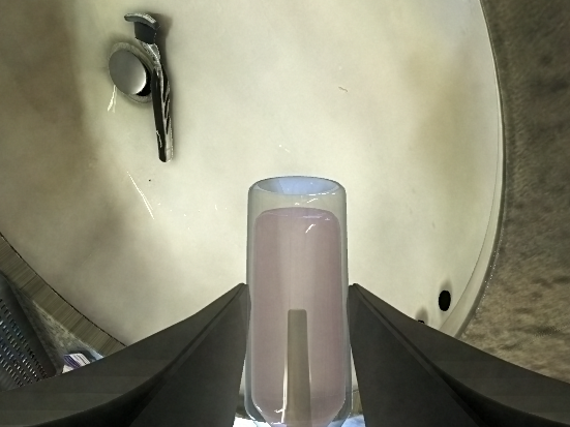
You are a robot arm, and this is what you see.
What's the depth of the small translucent bottle located at (294, 213) in this frame? Report lengths in metres. Number only.
=> 0.106
Quick check: how far is the spot at pixel (151, 37) from the shaving razor located at (147, 29)? Report lengths in metres. Number only.
=> 0.006
Please report the distance between the lens and the shaving razor located at (147, 29). Report lengths in metres. Number only.
=> 0.277
Range to the spot at pixel (469, 339)? Report lengths in metres. Number only.
=> 0.162
Work out how far the spot at pixel (501, 377) is from the camera's viewpoint. Report lengths in metres. Number only.
=> 0.046
Out of the spot at pixel (551, 372) and the spot at pixel (275, 84), which is closer in?
=> spot at pixel (551, 372)
Which is closer: the spot at pixel (385, 41), the spot at pixel (151, 37)?
=> spot at pixel (385, 41)
How far away does the spot at pixel (518, 287) sit from the point where this was shot? Report lengths in metres. Number only.
=> 0.135
